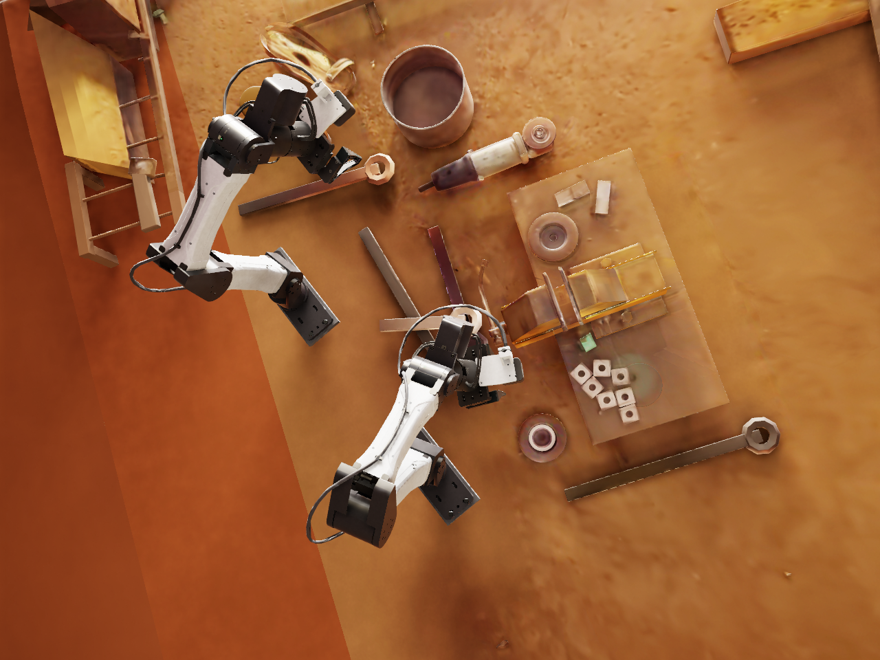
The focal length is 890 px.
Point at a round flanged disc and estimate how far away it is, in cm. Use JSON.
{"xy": [539, 441], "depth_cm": 182.5}
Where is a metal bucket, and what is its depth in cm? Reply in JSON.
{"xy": [435, 101], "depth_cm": 195.1}
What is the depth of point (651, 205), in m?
1.747
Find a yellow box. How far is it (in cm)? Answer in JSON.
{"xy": [92, 133], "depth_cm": 203.0}
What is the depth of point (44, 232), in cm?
213.7
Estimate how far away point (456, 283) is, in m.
1.903
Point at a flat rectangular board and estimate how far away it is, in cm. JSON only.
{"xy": [655, 354], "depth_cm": 169.8}
